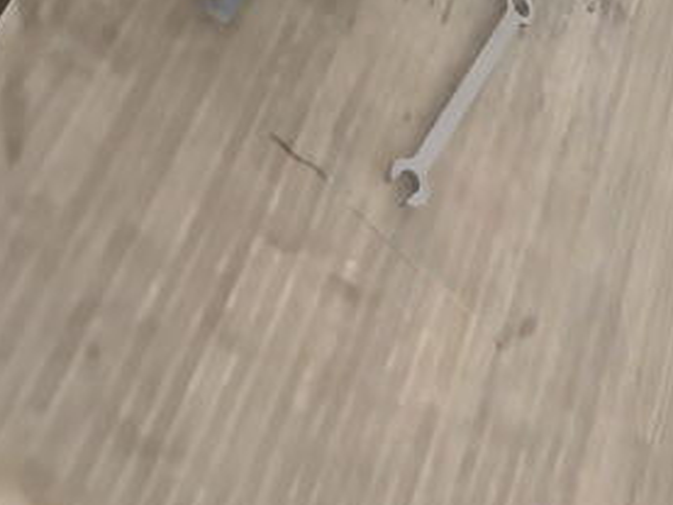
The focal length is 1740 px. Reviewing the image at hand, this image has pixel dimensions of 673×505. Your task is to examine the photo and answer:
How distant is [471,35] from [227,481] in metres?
0.221

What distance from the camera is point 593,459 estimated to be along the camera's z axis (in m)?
0.613

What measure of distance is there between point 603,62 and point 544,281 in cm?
11.4

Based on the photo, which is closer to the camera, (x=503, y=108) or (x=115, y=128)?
(x=115, y=128)

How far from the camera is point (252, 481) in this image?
1.663ft

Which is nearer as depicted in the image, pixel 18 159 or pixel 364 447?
pixel 18 159

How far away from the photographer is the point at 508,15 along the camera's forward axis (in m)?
0.658

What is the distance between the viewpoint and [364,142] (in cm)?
58.7

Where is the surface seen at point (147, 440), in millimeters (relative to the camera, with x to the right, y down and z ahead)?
(-53, 52, 486)

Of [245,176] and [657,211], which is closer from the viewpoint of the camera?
[245,176]

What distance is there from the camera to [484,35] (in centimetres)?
65.1

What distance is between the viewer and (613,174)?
2.219 ft

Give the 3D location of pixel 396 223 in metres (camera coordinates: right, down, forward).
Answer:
(0.020, -0.010, 0.585)

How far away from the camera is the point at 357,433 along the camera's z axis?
21.31 inches

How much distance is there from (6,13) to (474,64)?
0.648 feet

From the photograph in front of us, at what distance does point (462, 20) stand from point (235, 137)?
134 millimetres

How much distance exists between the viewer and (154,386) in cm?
49.4
